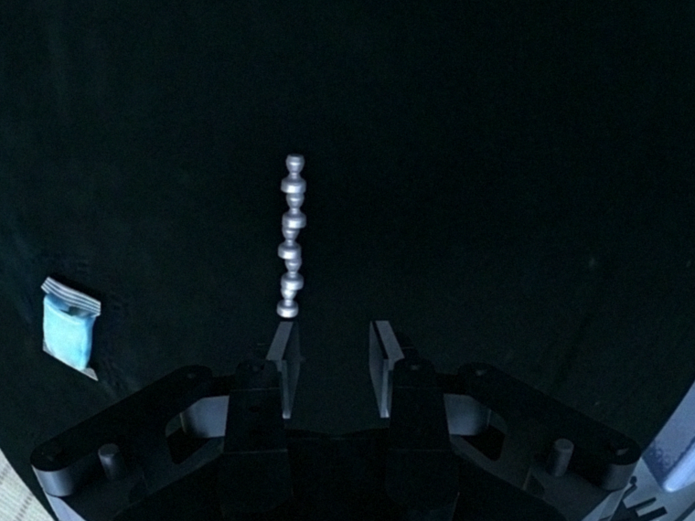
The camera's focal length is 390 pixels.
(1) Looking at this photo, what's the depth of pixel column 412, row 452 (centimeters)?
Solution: 6.3 centimeters.
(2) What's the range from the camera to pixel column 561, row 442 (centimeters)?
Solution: 7.1 centimeters.
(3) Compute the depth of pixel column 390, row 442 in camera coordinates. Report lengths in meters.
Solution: 0.070 meters.
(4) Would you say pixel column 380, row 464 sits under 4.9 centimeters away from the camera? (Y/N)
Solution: N.
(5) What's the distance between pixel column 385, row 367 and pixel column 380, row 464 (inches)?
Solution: 1.9 inches.
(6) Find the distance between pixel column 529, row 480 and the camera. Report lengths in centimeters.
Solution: 7.2 centimeters.
